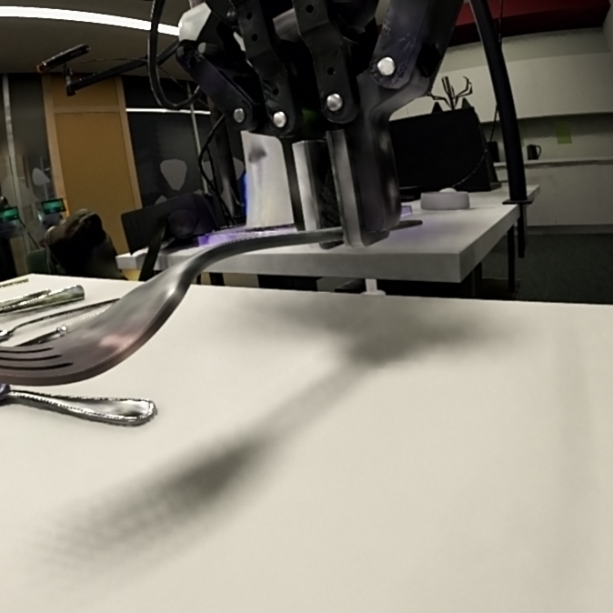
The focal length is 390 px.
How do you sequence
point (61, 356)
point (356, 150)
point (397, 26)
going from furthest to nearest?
point (356, 150), point (397, 26), point (61, 356)

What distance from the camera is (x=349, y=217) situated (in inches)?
4.56

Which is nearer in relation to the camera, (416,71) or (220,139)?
(416,71)

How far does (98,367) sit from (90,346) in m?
0.01

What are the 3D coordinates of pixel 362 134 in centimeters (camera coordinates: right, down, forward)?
(1.8, -5.1, 10.7)

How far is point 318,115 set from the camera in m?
0.12

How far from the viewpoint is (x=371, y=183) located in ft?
0.36

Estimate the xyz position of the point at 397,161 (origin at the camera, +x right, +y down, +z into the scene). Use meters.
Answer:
(0.295, -0.441, 1.120)

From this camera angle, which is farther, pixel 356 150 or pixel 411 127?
pixel 411 127

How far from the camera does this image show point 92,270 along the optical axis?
1.66m

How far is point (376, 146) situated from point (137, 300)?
81 millimetres

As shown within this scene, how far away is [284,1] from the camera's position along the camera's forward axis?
3.91 inches

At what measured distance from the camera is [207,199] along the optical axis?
63.7cm

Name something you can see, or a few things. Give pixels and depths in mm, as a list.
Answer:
- silver fork (71, 367): 53 mm

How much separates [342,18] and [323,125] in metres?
0.04

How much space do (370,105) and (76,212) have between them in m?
1.90

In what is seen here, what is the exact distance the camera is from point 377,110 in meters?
0.10

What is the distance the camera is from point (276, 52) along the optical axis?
104 millimetres
